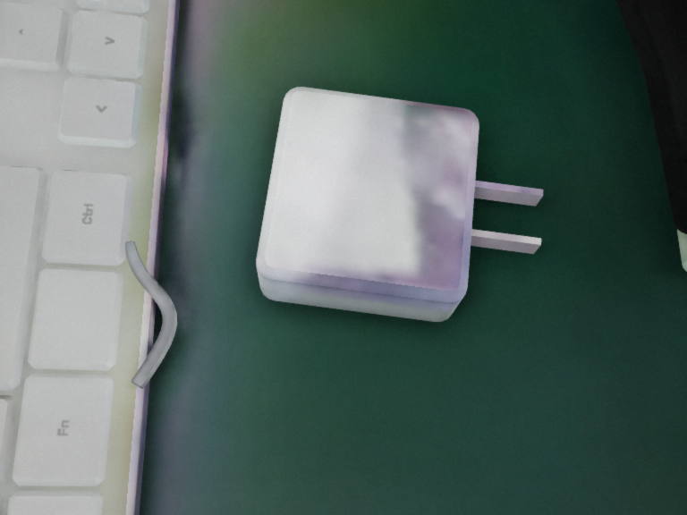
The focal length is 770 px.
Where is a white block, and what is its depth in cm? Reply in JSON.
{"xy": [401, 234], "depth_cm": 16.6}
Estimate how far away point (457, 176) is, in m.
0.171
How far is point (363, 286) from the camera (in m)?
0.162
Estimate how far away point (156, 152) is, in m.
0.183
